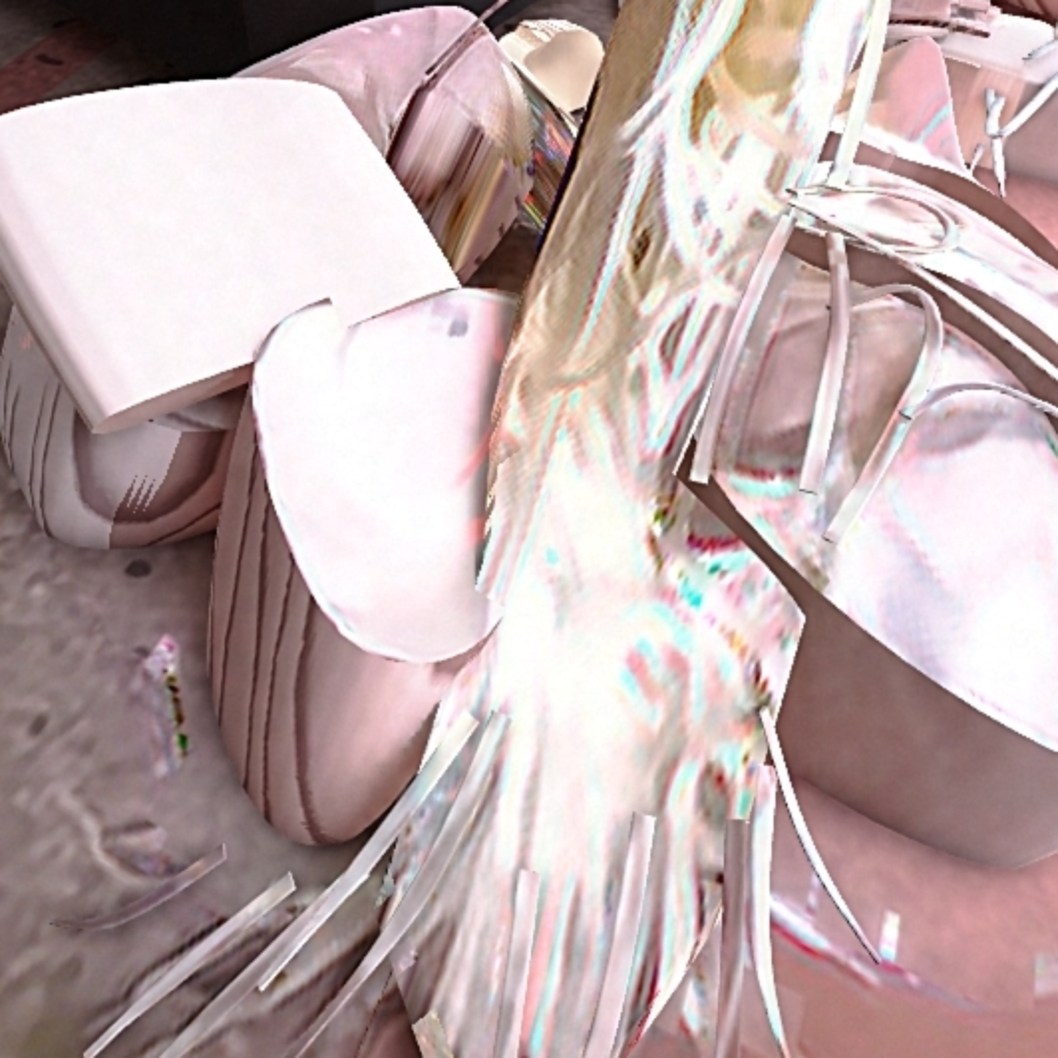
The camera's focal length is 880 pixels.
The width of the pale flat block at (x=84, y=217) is 0.179 metres.
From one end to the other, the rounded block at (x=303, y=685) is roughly 0.219 metres.
